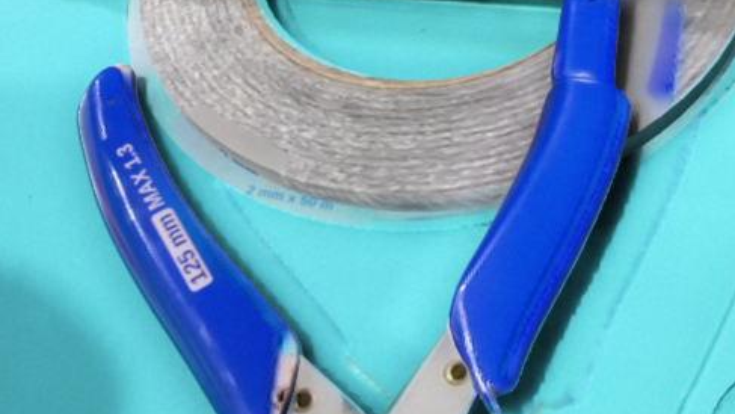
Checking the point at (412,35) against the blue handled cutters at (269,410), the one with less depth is the blue handled cutters at (269,410).
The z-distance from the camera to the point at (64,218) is 0.22 metres.
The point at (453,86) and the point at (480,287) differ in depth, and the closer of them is the point at (480,287).
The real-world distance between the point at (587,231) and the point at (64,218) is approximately 0.10 metres.
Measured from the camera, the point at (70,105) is 0.24 metres away.
